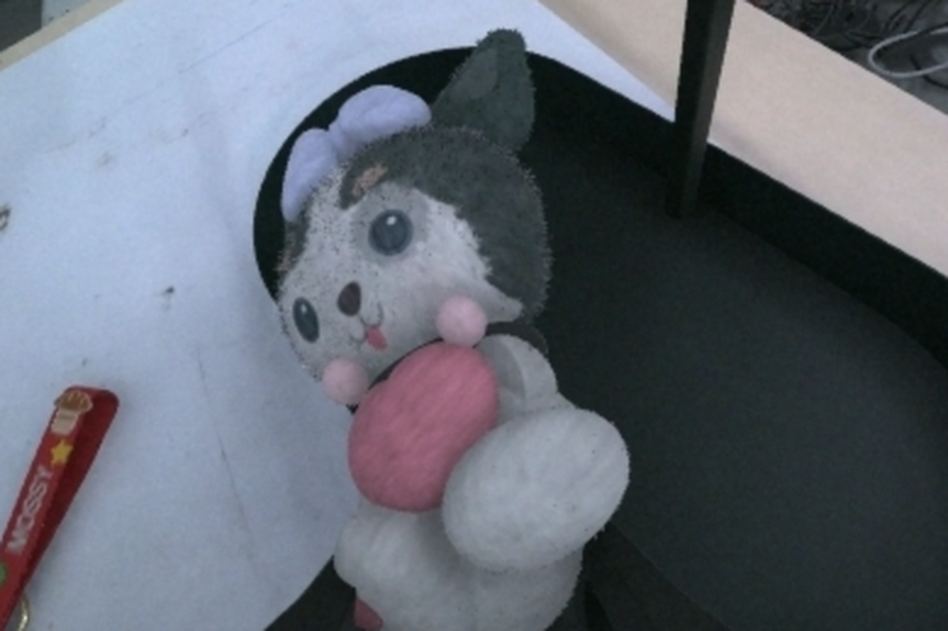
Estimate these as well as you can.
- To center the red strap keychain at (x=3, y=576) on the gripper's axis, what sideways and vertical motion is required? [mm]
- left 174 millimeters, down 91 millimeters
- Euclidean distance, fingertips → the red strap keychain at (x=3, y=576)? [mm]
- 205 millimeters
